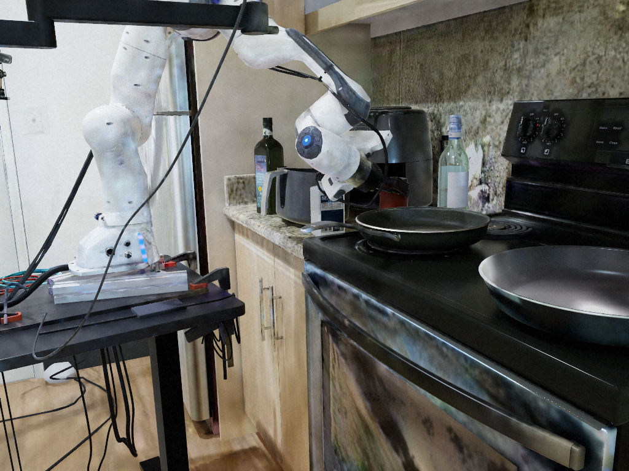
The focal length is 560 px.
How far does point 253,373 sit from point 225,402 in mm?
238

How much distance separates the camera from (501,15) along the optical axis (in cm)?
149.0

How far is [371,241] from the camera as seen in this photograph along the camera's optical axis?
1.108 m

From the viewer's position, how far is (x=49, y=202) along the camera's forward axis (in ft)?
8.499

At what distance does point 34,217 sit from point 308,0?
1605mm

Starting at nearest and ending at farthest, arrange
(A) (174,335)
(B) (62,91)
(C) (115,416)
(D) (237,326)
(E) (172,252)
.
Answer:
(C) (115,416), (D) (237,326), (A) (174,335), (E) (172,252), (B) (62,91)

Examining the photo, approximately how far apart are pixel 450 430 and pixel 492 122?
102.8 centimetres

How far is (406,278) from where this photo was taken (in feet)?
3.050

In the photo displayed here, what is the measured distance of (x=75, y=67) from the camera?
8.297 ft

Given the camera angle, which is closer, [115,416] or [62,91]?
[115,416]

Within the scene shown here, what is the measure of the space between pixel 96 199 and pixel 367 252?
1.967m

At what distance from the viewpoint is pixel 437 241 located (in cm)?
102.8

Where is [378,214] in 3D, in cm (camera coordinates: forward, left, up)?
(125.3, -14.5, 4.8)

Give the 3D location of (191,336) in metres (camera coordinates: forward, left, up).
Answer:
(1.396, 0.309, -0.255)

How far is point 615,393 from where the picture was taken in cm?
54.9

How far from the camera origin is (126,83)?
1.276 meters

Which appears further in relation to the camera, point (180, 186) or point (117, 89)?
point (180, 186)
